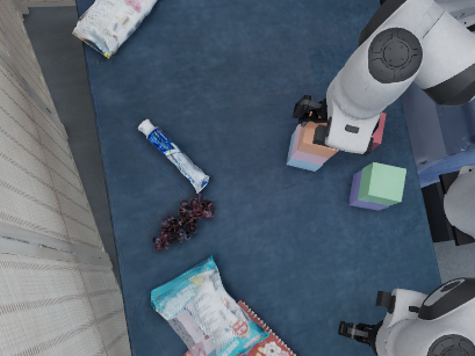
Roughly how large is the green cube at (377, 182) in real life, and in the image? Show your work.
Actual size ≈ 8.8 cm
Edge pixels: (361, 179), (402, 188)
Apparent size = √((402 − 361)² + (188 − 179)²) = 42 px
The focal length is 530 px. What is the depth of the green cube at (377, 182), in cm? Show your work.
Distance from the camera = focal length × actual size / apparent size = 530 × 8.8 / 42 = 111.0 cm
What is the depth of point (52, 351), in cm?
82.0
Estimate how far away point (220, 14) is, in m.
1.227
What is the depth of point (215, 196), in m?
1.180
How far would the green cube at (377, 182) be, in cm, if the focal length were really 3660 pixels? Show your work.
Distance from the camera = focal length × actual size / apparent size = 3660 × 8.8 / 42 = 766.9 cm
